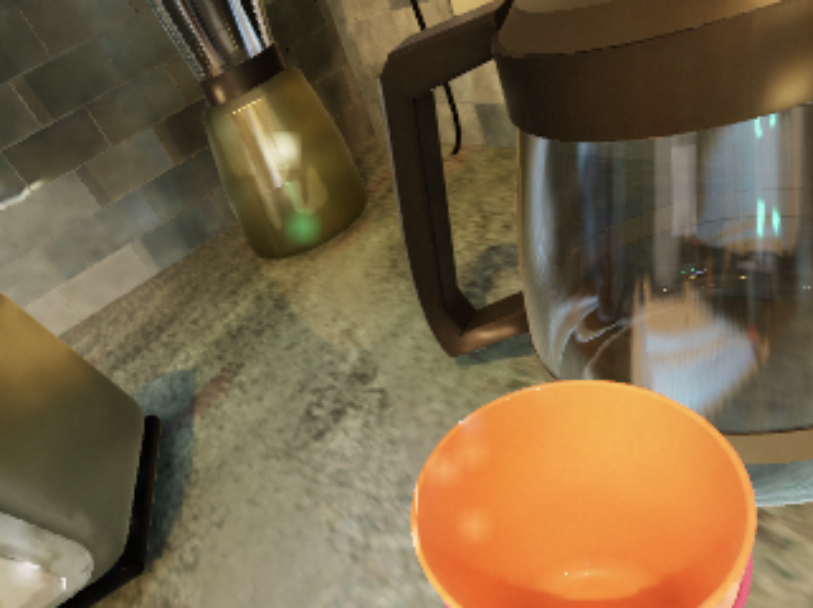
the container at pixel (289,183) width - 13.0 cm
